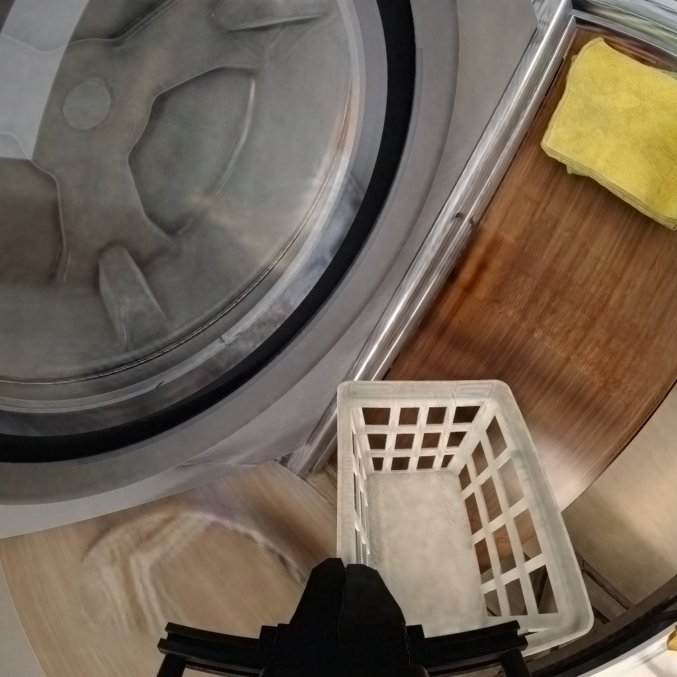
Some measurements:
**Question:** Which has the lower depth value, point x=474, y=261 or point x=549, y=562? Reply in plain English.
**Answer:** Point x=549, y=562, I think.

**Question:** Of the two, the white plastic basket seen at x=424, y=528 and point x=358, y=252, which is closest to the camera? Reply in plain English.
**Answer:** Point x=358, y=252 is the nearer one.

**Question:** Depth reading at point x=275, y=383, in centimetres? No need to be exact. Reply in plain English.
**Answer:** The camera is 14 cm from point x=275, y=383.

**Question:** How far is point x=611, y=516 from me, looking through this camera, in centimetres? No need to be exact. Reply in plain English.
**Answer:** The camera is 25 cm from point x=611, y=516.

**Question:** Who is nearer to the camera, point x=377, y=619 or point x=576, y=183? Reply in plain English.
**Answer:** Point x=377, y=619, I think.

